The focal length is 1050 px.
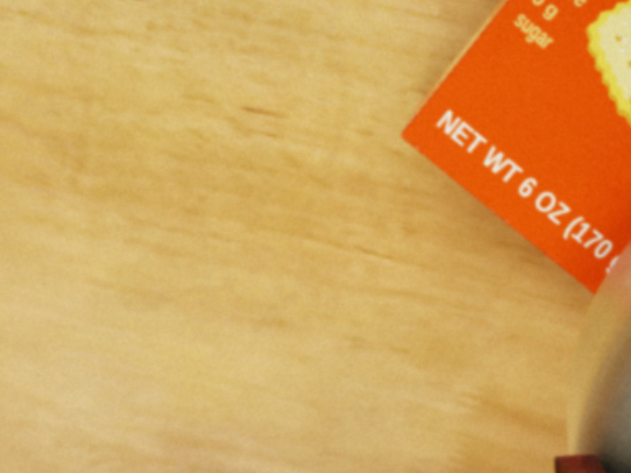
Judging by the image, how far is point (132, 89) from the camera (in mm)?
319

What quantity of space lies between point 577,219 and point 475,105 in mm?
36

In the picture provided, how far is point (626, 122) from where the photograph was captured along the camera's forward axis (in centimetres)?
24.0

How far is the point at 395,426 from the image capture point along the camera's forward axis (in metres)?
0.329

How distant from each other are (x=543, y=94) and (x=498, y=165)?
0.019 metres

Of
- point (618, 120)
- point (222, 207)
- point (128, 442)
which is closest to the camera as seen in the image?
point (618, 120)

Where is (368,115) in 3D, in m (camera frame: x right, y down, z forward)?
(0.016, -0.035, 0.309)

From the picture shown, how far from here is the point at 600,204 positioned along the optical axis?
244 millimetres

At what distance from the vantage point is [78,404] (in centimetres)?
34.4

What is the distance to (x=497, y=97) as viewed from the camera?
243 millimetres

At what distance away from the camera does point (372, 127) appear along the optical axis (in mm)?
310

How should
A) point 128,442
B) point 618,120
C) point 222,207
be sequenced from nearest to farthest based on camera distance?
point 618,120 → point 222,207 → point 128,442

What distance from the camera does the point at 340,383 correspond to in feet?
1.078

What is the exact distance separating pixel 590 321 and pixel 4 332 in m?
0.210

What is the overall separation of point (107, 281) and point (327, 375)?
0.075 meters

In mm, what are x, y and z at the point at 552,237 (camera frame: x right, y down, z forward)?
(57, 0, 247)

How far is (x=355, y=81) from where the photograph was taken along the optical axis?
0.308 m

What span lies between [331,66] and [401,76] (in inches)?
0.81

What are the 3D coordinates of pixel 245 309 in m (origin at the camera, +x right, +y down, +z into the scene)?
(-0.022, 0.023, 0.328)

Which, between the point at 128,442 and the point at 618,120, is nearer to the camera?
the point at 618,120

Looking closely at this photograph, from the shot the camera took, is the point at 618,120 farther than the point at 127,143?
No

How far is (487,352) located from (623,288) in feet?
0.451
